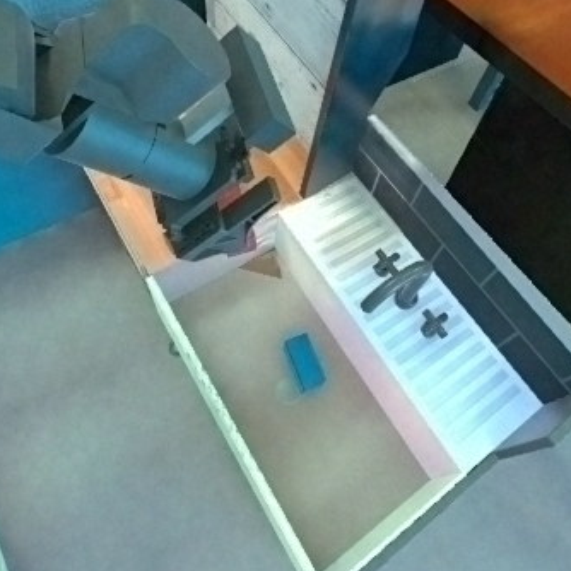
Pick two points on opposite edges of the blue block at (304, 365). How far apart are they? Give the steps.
Physical size ≈ 6.4 cm
Edges: (292, 336), (315, 389)
Apparent size = √((315 - 292)² + (389 - 336)²) = 58 px
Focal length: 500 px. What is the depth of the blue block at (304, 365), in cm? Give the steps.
Depth = focal length · physical size / apparent size = 500 · 6.4 / 58 = 55.2 cm
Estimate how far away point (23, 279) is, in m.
1.058
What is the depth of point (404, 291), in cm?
53.5
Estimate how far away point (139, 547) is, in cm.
84.4
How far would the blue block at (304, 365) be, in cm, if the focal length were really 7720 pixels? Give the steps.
Depth = focal length · physical size / apparent size = 7720 · 6.4 / 58 = 851.9 cm
